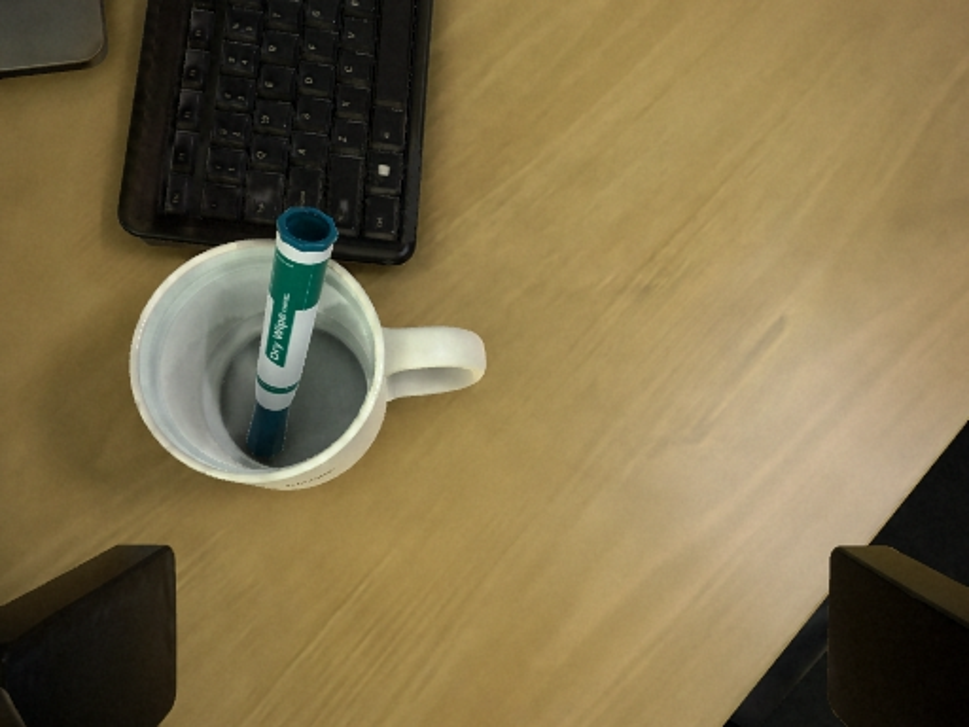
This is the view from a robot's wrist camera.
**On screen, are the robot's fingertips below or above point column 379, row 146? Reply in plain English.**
In the frame, the robot's fingertips are below point column 379, row 146.

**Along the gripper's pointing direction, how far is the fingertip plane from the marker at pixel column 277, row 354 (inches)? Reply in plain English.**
The fingertips would draw level with the marker at pixel column 277, row 354 after a forward move of 7.4 in.

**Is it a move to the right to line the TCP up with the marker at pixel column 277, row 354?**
no

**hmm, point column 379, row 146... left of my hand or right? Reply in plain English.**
Measured against the claw, point column 379, row 146 lies left.

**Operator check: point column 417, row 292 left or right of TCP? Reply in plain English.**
The lateral correction needed for point column 417, row 292 is to the left.

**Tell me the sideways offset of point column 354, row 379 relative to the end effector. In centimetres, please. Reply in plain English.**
The left-right offset of point column 354, row 379 with respect to the end effector is 6.3 cm left.

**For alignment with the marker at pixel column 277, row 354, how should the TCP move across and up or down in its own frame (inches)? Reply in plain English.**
To line the gripper up with the marker at pixel column 277, row 354 in its own frame, it should move 3.2 in left and 1.3 in up.

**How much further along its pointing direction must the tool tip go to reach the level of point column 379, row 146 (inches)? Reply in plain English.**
Measured along the approach axis, the fingertips are short of point column 379, row 146 by 11.3 in.

